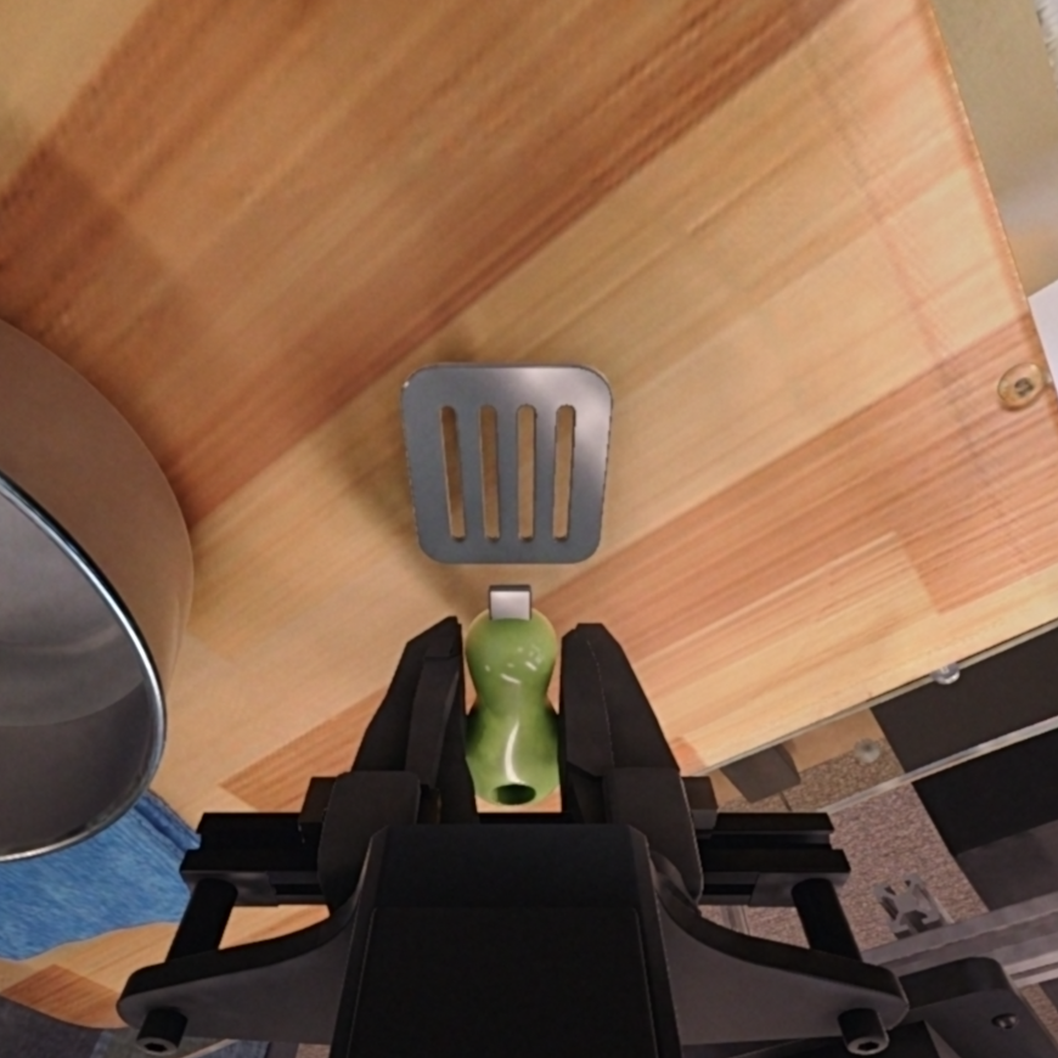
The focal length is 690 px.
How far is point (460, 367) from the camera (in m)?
0.10
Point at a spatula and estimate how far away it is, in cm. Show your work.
Position in the image: (587, 501)
Opposite edges: (407, 462), (607, 462)
Apparent size = 607 - 407 = 200 px
Actual size ~ 3.3 cm
Distance from the camera = focal length * actual size / apparent size = 690 * 3.3 / 200 = 11.4 cm
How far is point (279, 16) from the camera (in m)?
0.10
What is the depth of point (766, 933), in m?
1.26
